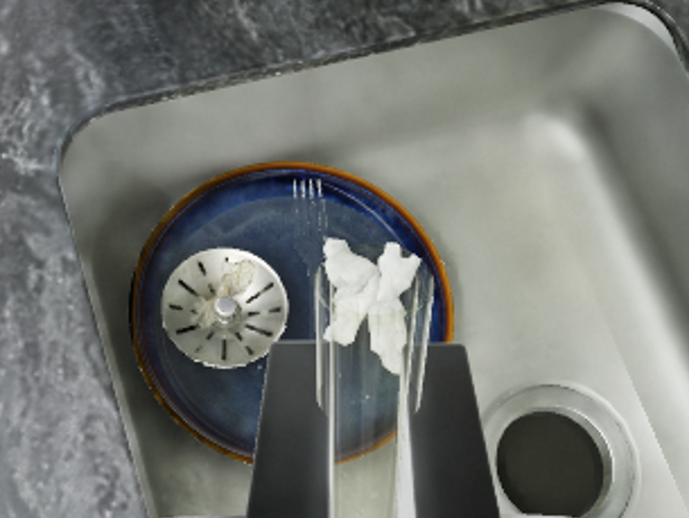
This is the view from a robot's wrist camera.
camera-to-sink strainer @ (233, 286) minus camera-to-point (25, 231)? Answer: 12.1 centimeters.
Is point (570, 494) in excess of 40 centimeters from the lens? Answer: Yes.
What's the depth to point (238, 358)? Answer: 55.0 centimeters.
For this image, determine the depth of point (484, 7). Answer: 54.8 centimeters.
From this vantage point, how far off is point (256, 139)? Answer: 58.5 centimeters.
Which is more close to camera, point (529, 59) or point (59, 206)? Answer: Point (59, 206).
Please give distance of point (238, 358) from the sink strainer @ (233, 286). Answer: 5.4 centimeters.
